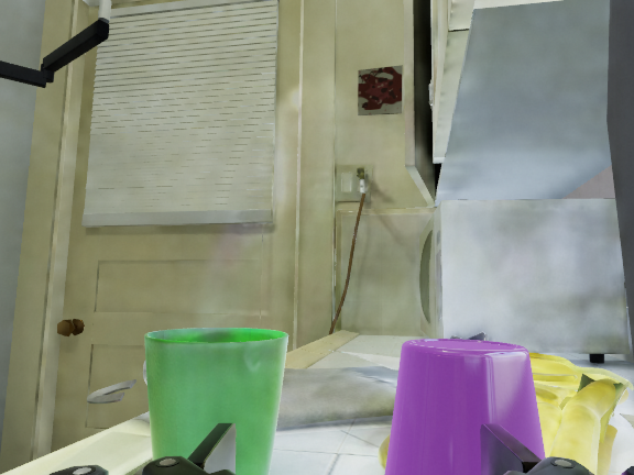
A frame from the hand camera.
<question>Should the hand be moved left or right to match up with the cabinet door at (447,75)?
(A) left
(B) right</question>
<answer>B</answer>
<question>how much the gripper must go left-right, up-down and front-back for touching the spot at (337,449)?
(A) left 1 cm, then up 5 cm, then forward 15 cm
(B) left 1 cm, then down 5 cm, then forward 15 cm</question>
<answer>B</answer>
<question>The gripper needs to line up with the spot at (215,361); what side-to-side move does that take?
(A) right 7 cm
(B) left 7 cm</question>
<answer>B</answer>
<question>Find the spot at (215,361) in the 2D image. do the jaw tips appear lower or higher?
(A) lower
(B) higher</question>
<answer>A</answer>
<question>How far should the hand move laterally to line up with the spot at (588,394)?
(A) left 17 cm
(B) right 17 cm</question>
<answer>B</answer>
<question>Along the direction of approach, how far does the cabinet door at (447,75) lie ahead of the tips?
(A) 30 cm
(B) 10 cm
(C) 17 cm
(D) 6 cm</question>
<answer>A</answer>
